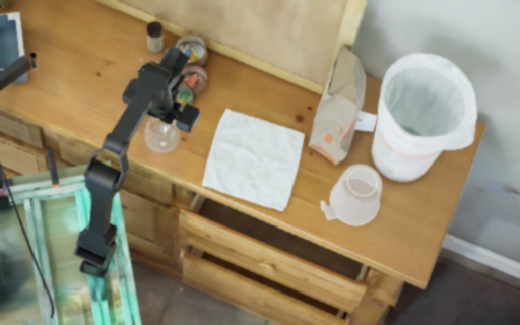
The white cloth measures 0.23 m across.
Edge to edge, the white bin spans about 0.23 m.
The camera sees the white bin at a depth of 2.78 m.
